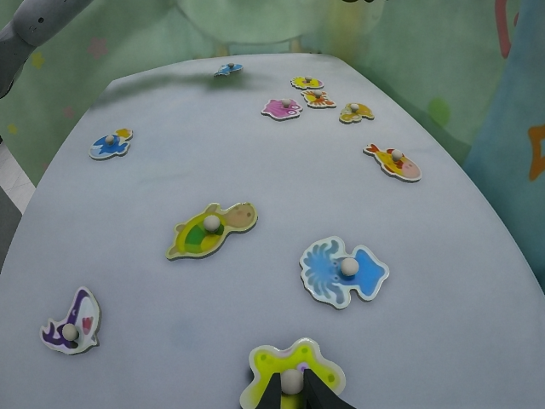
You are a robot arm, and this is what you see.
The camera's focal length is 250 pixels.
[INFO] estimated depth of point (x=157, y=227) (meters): 0.194
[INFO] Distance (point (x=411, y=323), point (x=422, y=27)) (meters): 0.408
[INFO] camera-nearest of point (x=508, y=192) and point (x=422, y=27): point (x=508, y=192)
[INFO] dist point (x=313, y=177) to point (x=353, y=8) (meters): 0.466
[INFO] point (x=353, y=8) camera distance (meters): 0.416
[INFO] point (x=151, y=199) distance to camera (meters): 0.214
